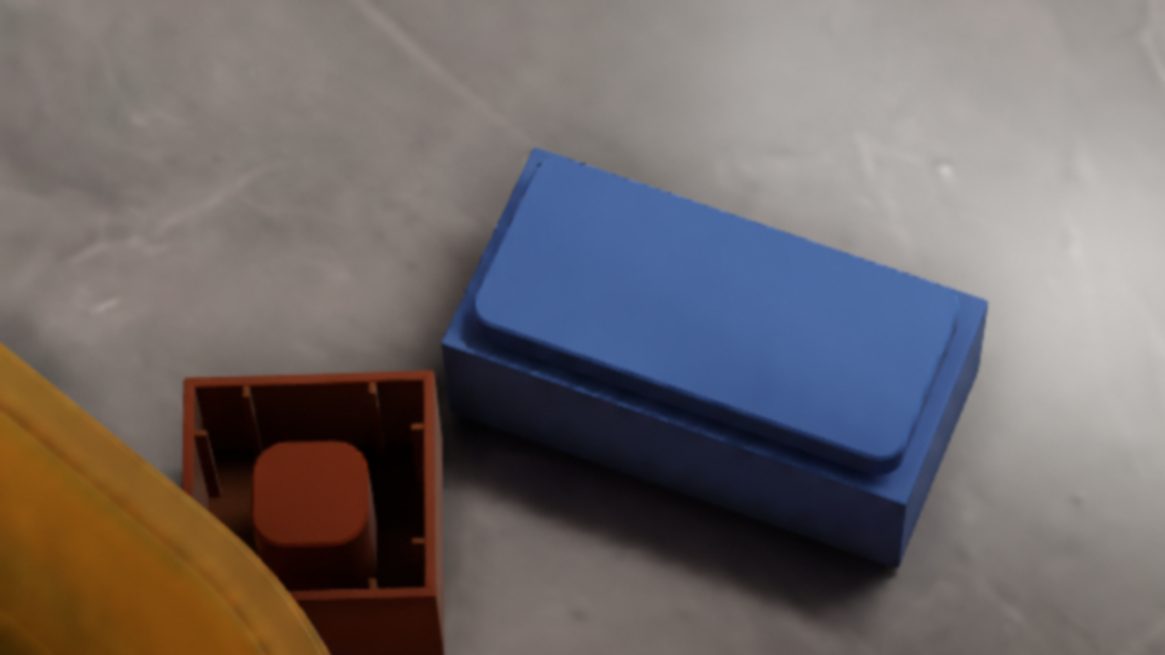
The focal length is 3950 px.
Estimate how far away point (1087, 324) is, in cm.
53.4
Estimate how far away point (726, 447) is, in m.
0.50
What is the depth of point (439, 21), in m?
0.55
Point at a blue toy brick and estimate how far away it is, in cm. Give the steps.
Pixel: (595, 306)
Edge pixels: (475, 270), (950, 437)
Size in pixels = √((950 − 475)² + (437 − 270)²) = 504 px
Physical size ≈ 6.5 cm
Distance = focal length × physical size / size in pixels = 3950 × 6.5 / 504 = 50.9 cm
